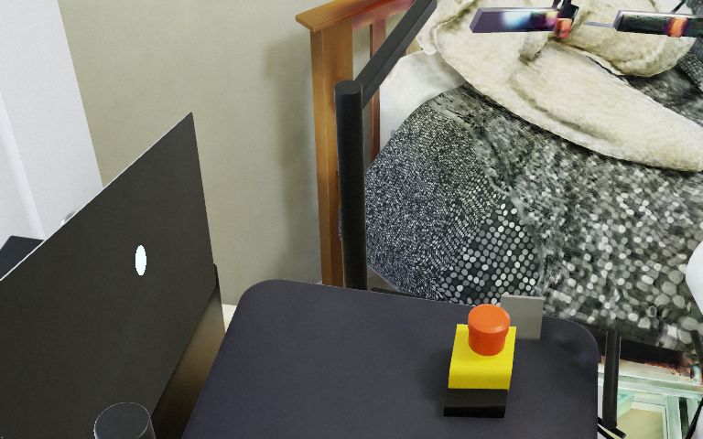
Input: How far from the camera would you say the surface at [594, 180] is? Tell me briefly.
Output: The depth is 5.4 ft.
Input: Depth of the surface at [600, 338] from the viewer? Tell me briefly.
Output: The depth is 4.3 ft.
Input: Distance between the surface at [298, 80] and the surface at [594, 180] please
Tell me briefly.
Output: Estimated: 2.3 ft.
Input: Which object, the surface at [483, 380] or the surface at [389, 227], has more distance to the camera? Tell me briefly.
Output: Looks like the surface at [389, 227].
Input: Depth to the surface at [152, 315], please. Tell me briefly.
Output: Roughly 3.4 ft.
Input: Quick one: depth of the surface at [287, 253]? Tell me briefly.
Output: The depth is 7.6 ft.
